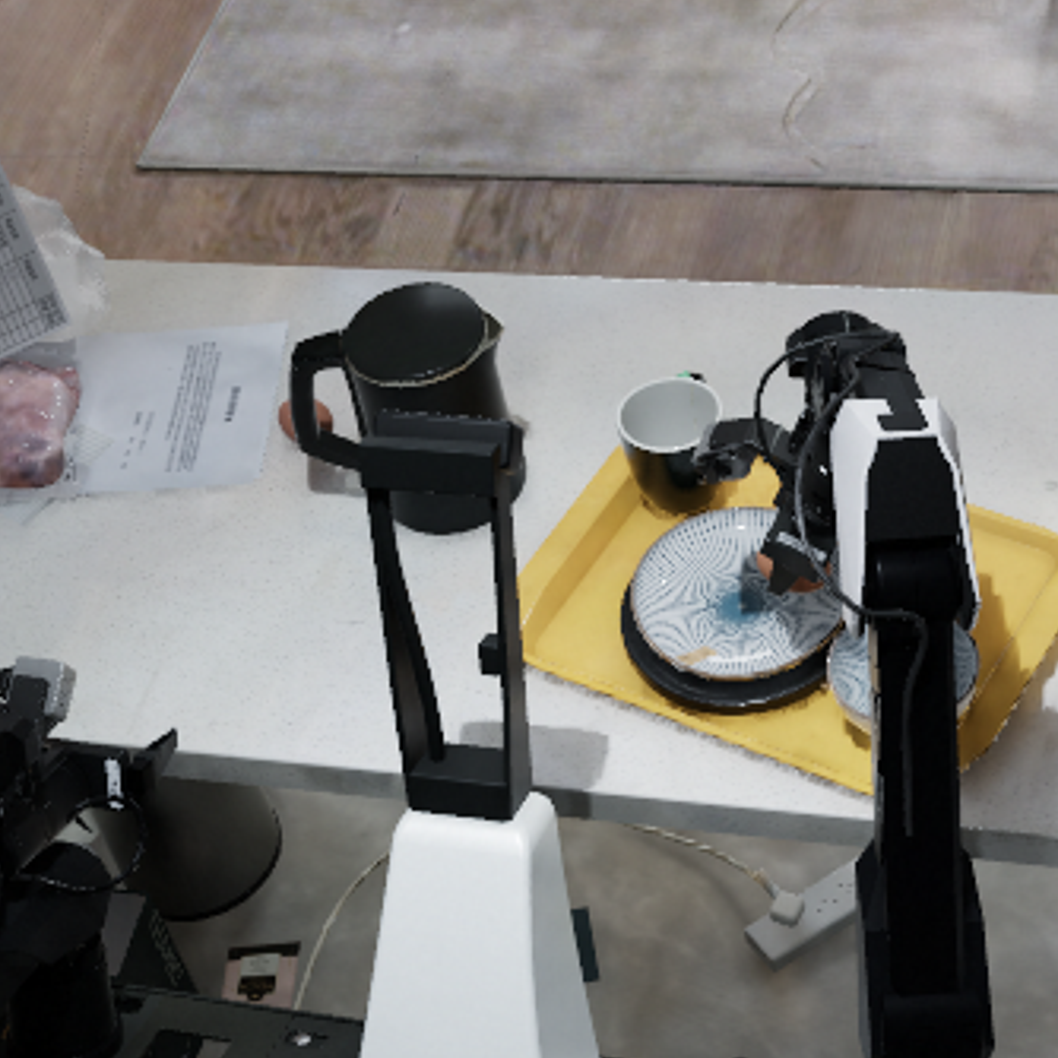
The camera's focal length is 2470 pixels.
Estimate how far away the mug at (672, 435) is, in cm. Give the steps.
Real size ≈ 11.7 cm
Endpoints: (663, 380), (686, 515)
Apparent size = √((686 - 663)² + (515 - 380)²) = 137 px
Distance from the camera = focal length × real size / apparent size = 2470 × 11.7 / 137 = 210.9 cm
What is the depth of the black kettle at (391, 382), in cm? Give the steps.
Real size ≈ 20.5 cm
Endpoints: (294, 428), (503, 330)
Apparent size = √((503 - 294)² + (428 - 330)²) = 231 px
Distance from the camera = focal length × real size / apparent size = 2470 × 20.5 / 231 = 219.2 cm
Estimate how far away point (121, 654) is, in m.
2.130
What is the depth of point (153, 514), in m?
2.241
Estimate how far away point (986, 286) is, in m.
3.498
